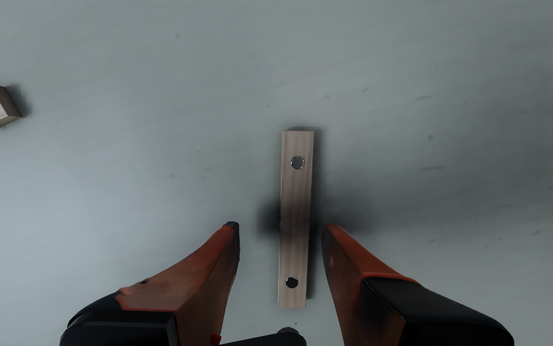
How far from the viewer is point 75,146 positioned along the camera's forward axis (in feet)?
0.412

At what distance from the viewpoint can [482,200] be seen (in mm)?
133

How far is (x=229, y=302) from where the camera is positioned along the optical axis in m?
0.142

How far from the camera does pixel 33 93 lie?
121mm

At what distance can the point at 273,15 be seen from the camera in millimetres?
116

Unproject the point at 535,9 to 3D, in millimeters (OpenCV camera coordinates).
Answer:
(140, -89, 117)

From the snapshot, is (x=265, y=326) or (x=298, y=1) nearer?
(x=298, y=1)

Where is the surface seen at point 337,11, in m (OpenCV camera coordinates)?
(0.033, -0.087, 0.116)

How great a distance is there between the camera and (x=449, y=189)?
13.2 centimetres

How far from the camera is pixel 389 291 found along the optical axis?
0.202ft

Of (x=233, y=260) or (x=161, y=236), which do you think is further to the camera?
(x=161, y=236)

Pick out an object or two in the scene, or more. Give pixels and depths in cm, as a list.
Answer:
- wooden stick (298, 210): 12.5 cm

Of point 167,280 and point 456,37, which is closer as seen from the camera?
point 167,280

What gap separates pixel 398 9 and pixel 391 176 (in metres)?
0.091

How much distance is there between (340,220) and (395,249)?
1.61 inches

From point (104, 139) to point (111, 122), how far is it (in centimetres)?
1.1

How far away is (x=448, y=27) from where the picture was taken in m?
0.118

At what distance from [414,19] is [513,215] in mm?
133
